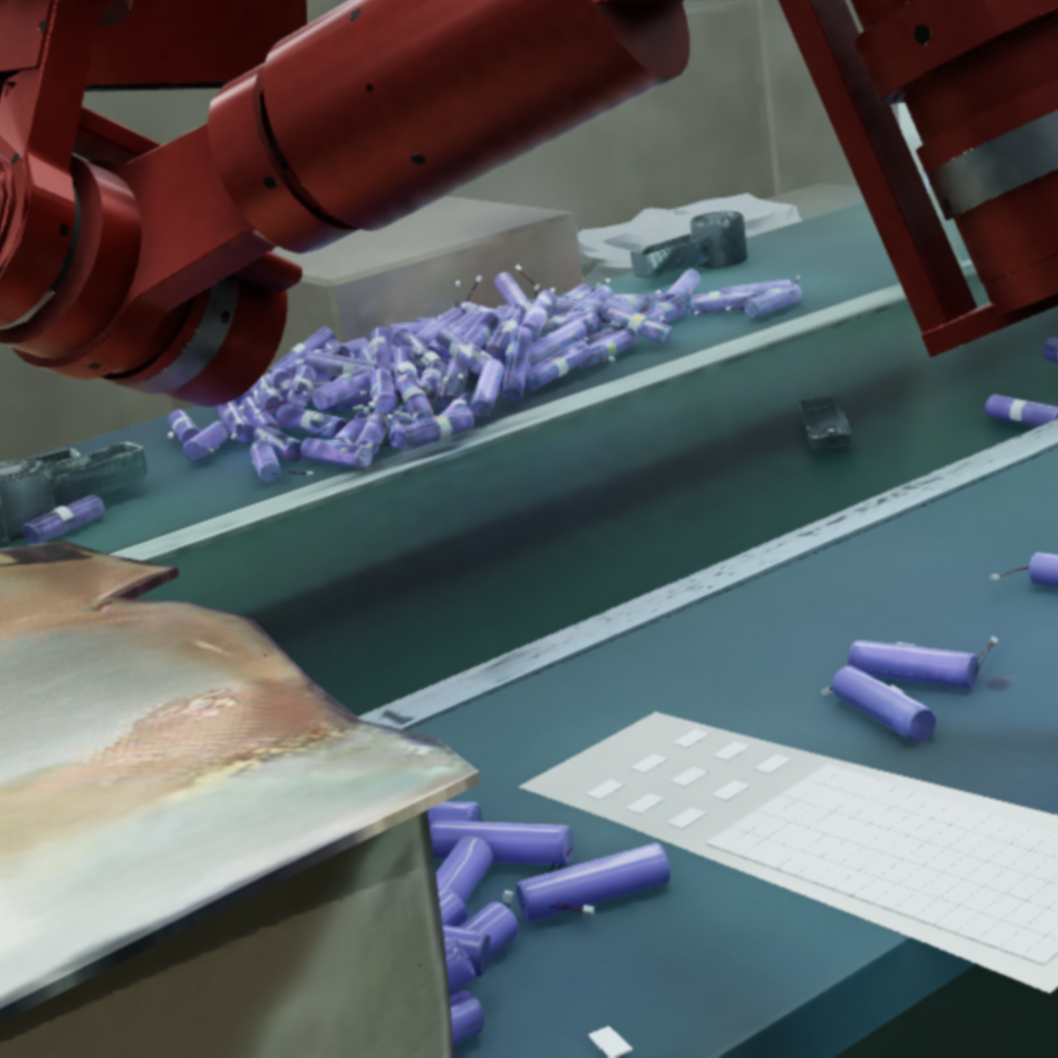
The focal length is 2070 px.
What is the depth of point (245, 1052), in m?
0.60
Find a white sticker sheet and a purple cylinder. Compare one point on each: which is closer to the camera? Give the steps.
White sticker sheet: at (875, 835), depth ≈ 94.2 cm
Purple cylinder: at (862, 655), depth ≈ 109.9 cm
Compare the depths: 94.2 < 109.9
Closer to the camera: white sticker sheet
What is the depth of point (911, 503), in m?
1.35
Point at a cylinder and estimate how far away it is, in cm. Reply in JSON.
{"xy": [535, 838], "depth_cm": 95.0}
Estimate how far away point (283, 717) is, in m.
0.68
